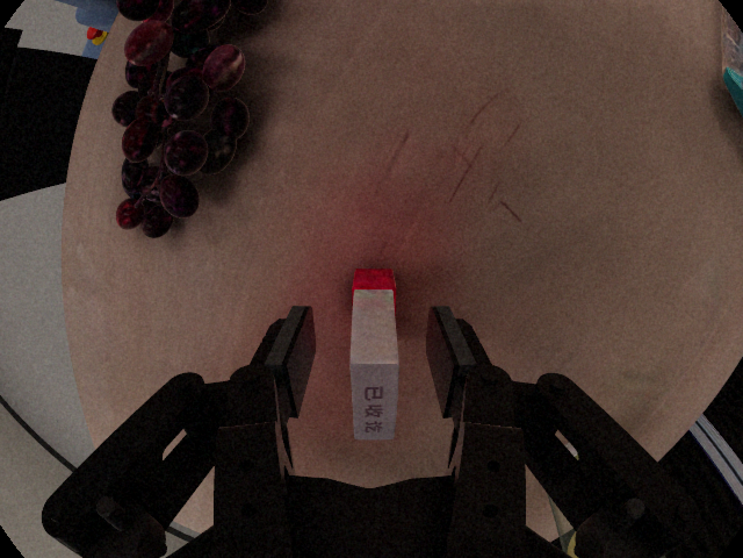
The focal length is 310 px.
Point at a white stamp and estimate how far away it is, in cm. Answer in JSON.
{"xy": [374, 284], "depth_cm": 12.2}
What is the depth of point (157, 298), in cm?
14.6
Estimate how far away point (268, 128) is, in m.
0.115
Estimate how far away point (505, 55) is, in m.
0.100
